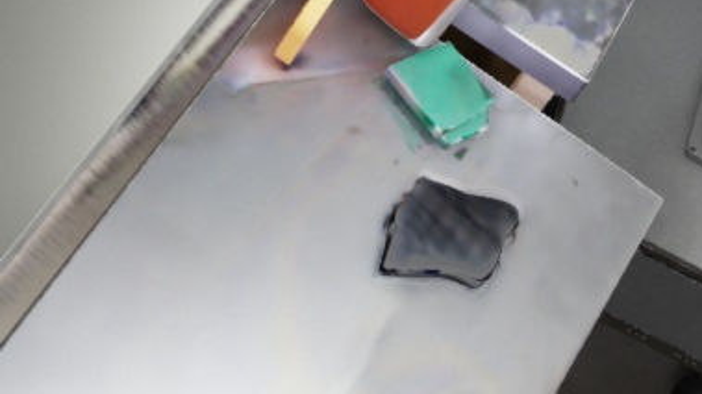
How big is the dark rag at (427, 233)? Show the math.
True size ≈ 12.1 cm
Edges: (389, 221), (499, 255)
Size in the image = √((499 − 389)² + (255 − 221)²) = 115 px
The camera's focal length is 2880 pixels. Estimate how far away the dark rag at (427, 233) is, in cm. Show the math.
Distance from the camera = focal length × true size ÷ size in the image = 2880 × 12.1 ÷ 115 = 303.0 cm
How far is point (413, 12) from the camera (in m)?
3.022
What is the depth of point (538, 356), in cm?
287.3
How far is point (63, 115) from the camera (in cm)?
161.3
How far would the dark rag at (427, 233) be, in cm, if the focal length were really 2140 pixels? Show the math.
Distance from the camera = focal length × true size ÷ size in the image = 2140 × 12.1 ÷ 115 = 225.2 cm
